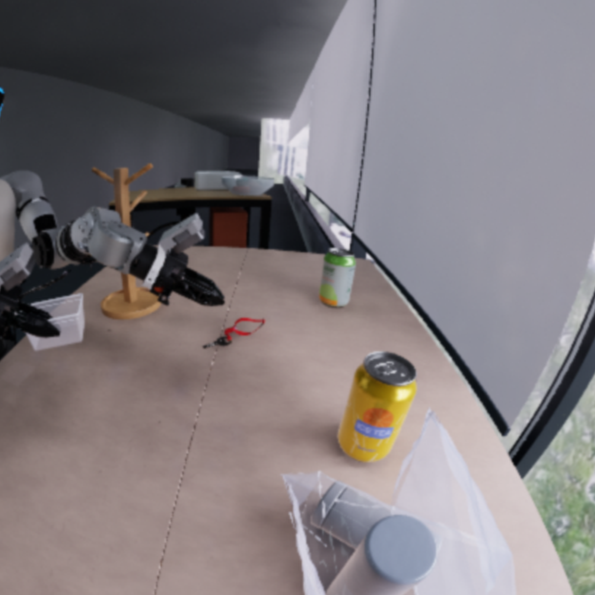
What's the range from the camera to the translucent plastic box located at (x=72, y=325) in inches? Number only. 14.8
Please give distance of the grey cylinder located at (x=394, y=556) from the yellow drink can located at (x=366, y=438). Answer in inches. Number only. 7.0
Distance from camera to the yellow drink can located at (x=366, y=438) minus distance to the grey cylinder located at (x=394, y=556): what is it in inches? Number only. 6.9
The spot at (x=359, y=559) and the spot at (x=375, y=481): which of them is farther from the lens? spot at (x=375, y=481)
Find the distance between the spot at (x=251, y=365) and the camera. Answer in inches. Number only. 18.8
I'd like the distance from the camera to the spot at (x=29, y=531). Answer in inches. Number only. 7.0
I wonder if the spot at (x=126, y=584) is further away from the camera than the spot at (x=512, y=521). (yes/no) No
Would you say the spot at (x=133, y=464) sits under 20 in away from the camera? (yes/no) Yes
